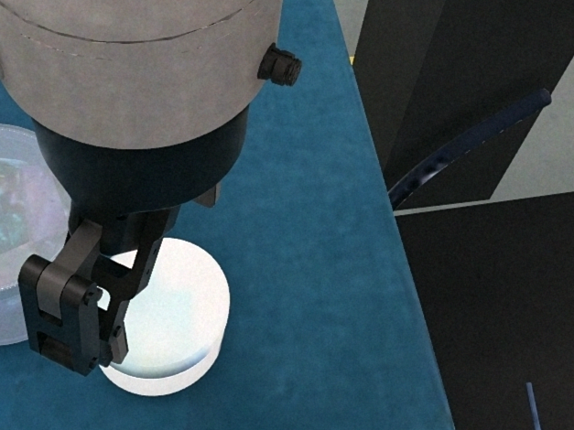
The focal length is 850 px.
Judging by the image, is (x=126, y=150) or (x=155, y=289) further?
(x=155, y=289)

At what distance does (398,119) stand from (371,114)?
8.6cm

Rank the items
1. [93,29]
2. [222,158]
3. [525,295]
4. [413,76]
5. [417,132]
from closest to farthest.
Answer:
[93,29]
[222,158]
[413,76]
[417,132]
[525,295]

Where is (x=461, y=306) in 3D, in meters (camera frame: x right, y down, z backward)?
(0.234, 0.122, -1.166)

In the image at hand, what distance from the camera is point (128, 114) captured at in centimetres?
22.8

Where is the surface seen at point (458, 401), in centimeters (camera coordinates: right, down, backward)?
(21.6, 23.6, -110.0)

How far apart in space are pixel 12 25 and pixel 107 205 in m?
0.09

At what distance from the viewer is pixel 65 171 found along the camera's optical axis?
0.28m

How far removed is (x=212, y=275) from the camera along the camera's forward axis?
0.44 meters

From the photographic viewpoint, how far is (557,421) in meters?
1.10

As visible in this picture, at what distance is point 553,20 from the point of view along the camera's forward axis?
2.352ft

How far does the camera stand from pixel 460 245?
121.1cm

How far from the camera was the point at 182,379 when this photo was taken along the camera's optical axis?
17.04 inches

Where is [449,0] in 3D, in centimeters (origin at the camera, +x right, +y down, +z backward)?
(12.4, -16.5, -66.9)

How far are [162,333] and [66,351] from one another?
9.9 centimetres

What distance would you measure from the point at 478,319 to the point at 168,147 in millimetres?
960

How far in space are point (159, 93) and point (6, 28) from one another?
4.2 centimetres

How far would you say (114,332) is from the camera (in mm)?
337

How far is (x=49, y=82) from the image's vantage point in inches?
8.74

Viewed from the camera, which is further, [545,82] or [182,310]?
[545,82]

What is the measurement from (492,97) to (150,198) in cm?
57.7

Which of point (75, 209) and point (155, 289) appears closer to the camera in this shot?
point (75, 209)

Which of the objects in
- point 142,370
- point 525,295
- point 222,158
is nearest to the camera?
point 222,158
